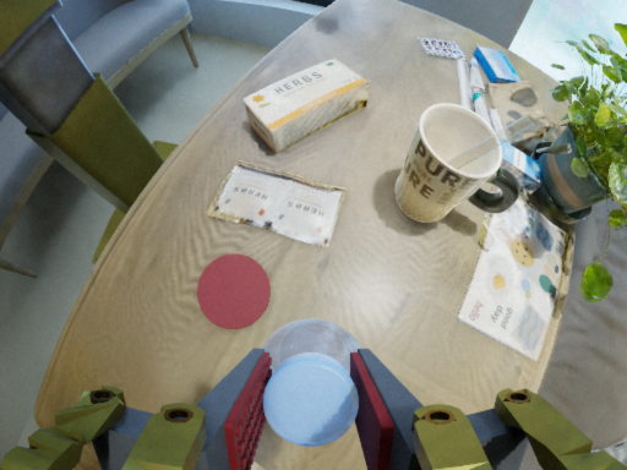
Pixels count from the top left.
[request] Quick one: depth of the white leaflet at (510, 277)?
[reply] Approximately 12.7 inches
[request] Need depth of the green plant at (583, 171) from the camera.
[reply] Approximately 9.8 inches
[request] The red round coaster at (221, 288) or the mug at (425, 162): which one is farther away from the camera?
[reply] The red round coaster
[request] Measure the straight-line distance from the white leaflet at (510, 277) to the mug at (425, 162).
[reply] Approximately 8.5 inches
[request] Are the camera and the blister pack at (440, 48) separated by more than 10 inches? (Y/N)
[reply] Y
[request] How far into the scene is the white rectangular packet at (279, 207), counting from the camera?
[reply] Approximately 13.8 inches
